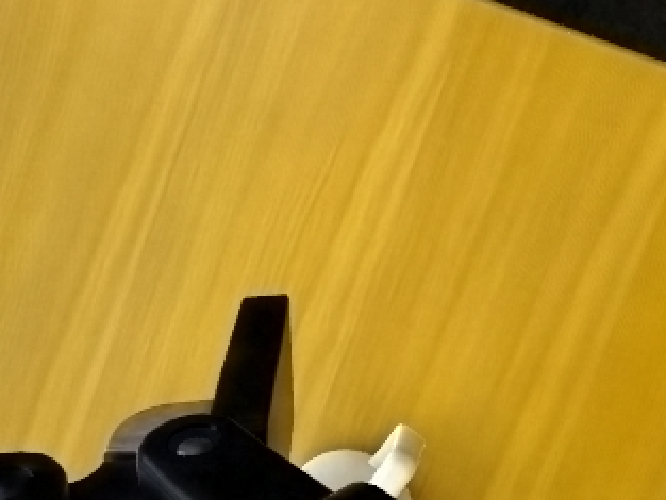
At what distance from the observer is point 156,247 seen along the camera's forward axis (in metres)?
0.618

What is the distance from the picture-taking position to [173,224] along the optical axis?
613 millimetres

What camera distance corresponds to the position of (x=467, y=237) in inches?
22.55

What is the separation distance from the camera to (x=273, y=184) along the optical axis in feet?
1.948

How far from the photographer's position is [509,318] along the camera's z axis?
1.889ft

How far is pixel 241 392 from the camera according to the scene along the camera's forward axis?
127mm
